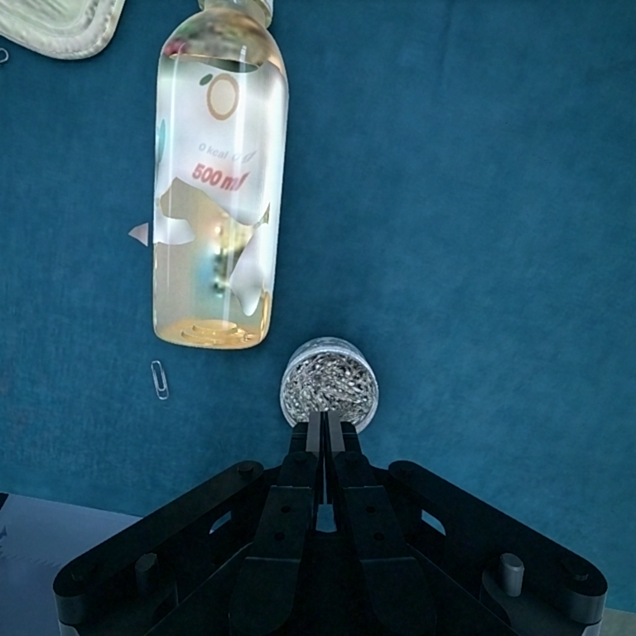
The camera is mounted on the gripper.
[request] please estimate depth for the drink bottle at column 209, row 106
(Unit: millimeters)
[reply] 157 millimeters.
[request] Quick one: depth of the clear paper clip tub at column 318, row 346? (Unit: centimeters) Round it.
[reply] 22 centimeters.
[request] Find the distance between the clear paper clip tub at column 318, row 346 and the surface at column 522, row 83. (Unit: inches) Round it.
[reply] 8 inches.
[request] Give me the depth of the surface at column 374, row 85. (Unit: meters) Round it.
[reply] 0.21 meters.
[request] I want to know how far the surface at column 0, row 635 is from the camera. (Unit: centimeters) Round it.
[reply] 32 centimeters.
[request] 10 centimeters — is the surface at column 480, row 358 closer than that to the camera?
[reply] No.
